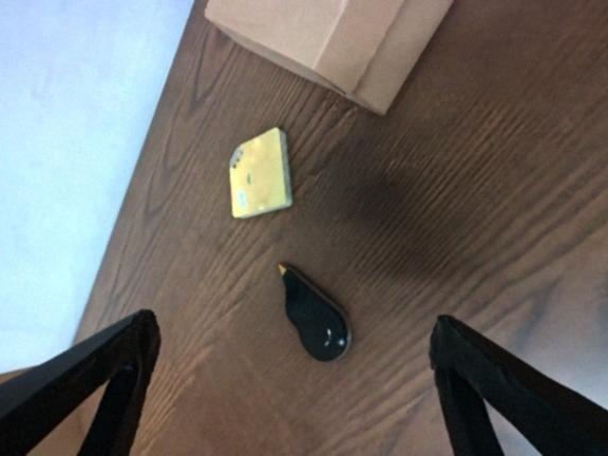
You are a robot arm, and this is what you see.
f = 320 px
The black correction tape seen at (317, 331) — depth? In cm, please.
27.2
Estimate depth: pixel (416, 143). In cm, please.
24.4
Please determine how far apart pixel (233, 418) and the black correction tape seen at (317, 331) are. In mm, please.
178
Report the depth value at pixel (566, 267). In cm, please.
18.8
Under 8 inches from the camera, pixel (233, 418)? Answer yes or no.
No.
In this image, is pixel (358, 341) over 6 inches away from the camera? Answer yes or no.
Yes.
